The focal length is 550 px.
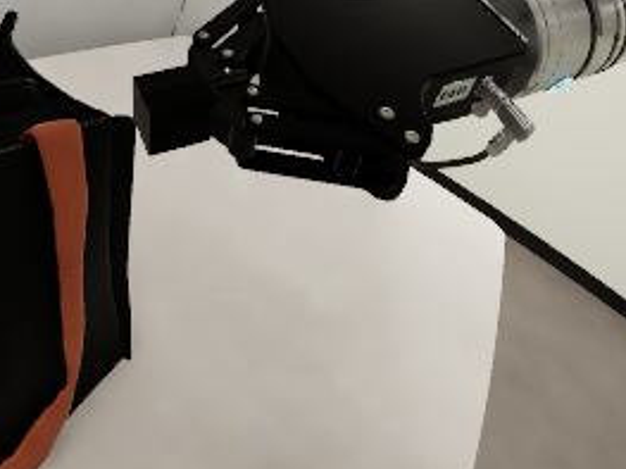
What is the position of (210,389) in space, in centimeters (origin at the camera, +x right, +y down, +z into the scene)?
(-6.2, 10.0, 34.1)

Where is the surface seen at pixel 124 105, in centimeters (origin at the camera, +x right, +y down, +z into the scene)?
(-20.6, -14.1, 56.8)

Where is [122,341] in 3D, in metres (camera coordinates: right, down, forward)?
(-0.115, 0.069, 0.323)

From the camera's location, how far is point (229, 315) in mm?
402

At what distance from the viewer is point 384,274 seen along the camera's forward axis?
1.799ft

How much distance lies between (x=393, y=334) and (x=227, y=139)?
1.185 feet

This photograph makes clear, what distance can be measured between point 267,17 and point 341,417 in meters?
0.291

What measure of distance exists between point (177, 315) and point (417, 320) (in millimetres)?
239

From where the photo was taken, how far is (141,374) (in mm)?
322

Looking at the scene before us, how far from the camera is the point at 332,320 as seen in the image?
0.455 meters

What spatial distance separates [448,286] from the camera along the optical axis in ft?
1.938

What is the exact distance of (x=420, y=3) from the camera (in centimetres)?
19.0

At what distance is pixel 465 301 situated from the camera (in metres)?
0.584

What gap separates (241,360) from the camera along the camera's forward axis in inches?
14.70

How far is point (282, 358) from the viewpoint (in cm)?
39.4
